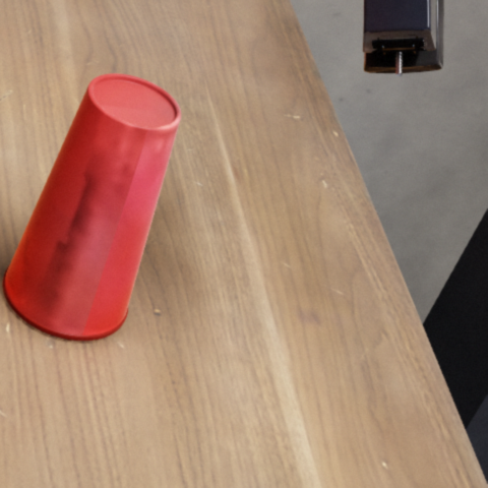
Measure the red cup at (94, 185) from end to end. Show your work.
Physical span ≈ 14.9 cm
Endpoints: (54, 336), (125, 74)
Span in the image = √((125 − 54)² + (336 − 74)²) = 271 px
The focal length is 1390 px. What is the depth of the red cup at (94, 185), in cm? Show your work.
Depth = focal length × physical span / span in the image = 1390 × 14.9 / 271 = 76.4 cm
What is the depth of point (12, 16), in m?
1.045
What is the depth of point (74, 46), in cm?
104.0
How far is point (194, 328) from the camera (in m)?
0.818
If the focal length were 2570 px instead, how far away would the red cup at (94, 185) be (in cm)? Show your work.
Depth = focal length × physical span / span in the image = 2570 × 14.9 / 271 = 141.3 cm
